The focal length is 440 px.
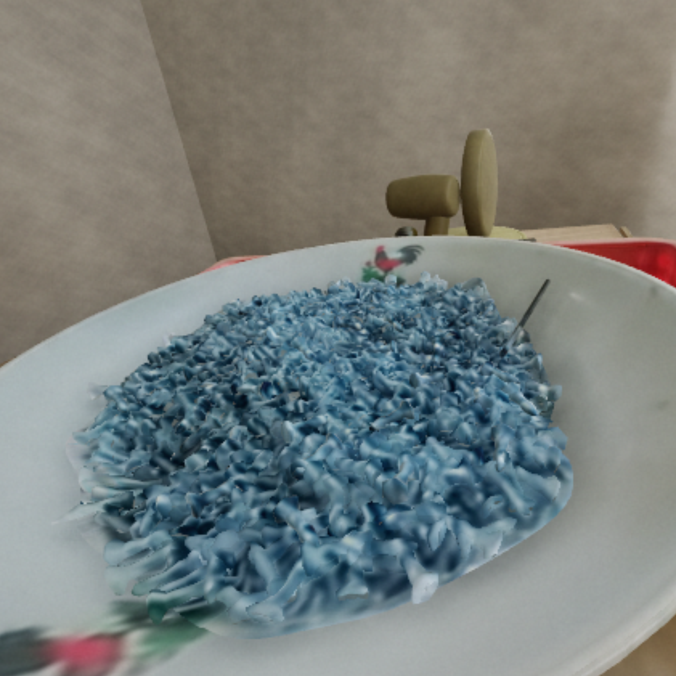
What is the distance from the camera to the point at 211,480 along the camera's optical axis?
0.105 m

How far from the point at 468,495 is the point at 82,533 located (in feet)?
0.276

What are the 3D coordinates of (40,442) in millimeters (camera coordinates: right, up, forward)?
(-83, -29, 134)

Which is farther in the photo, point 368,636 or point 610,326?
point 610,326

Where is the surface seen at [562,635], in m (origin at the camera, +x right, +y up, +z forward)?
(0.028, -0.036, 0.052)

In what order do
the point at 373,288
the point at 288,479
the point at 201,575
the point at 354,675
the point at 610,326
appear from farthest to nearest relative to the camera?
the point at 373,288 → the point at 610,326 → the point at 288,479 → the point at 201,575 → the point at 354,675

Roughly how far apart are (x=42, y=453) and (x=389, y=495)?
102 millimetres

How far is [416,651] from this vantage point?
5.8 cm

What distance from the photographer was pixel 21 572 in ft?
0.296

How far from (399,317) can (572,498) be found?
109mm

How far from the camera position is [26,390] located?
150 millimetres

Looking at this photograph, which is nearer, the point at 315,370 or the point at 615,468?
the point at 615,468

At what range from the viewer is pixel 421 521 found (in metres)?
0.081

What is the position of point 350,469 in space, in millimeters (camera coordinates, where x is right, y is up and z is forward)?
(4, -29, 98)

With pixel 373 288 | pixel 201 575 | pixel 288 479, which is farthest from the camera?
pixel 373 288

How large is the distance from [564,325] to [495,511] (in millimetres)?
91

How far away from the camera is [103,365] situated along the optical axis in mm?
172

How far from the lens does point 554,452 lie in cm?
9.0

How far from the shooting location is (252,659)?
6.5cm

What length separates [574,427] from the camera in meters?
0.107

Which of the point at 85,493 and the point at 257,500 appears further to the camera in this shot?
the point at 85,493

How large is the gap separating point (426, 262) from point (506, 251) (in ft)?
0.130

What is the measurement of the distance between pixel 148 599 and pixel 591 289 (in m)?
0.155
